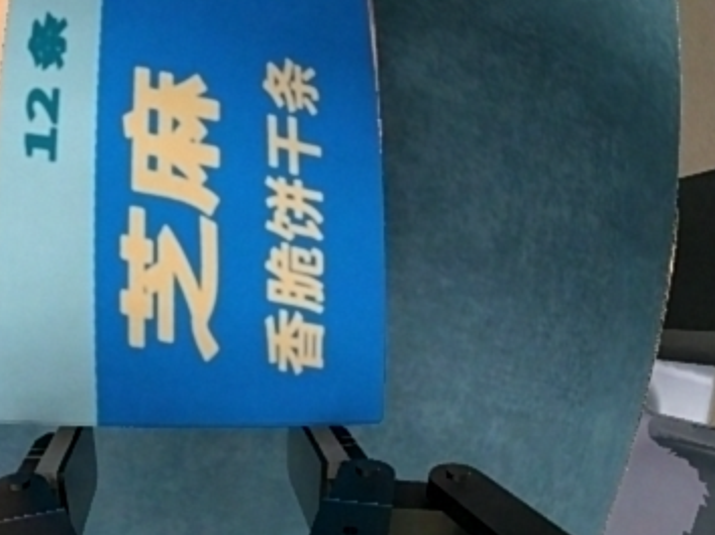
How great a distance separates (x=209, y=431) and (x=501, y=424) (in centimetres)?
14.2

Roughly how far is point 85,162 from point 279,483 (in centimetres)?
16.7

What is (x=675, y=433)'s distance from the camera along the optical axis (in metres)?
0.451

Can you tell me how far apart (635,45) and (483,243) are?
0.614 feet

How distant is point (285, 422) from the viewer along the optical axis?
0.126 meters

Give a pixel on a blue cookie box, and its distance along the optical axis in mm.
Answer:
(140,132), 119 mm

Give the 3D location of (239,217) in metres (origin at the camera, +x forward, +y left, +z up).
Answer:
(0.125, 0.027, 0.012)

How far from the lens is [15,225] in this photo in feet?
0.359

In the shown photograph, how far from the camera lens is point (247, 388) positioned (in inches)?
4.87

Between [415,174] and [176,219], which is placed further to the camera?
[415,174]

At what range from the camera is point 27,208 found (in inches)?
4.35

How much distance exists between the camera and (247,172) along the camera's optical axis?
0.126 m

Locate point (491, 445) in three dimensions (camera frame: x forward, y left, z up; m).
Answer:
(0.261, -0.069, -0.084)

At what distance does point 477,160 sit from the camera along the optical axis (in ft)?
0.884

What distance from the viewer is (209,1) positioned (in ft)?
0.415

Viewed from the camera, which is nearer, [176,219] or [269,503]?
[176,219]

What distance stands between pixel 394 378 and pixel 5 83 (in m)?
0.195

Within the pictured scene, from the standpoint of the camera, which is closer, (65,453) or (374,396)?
(65,453)
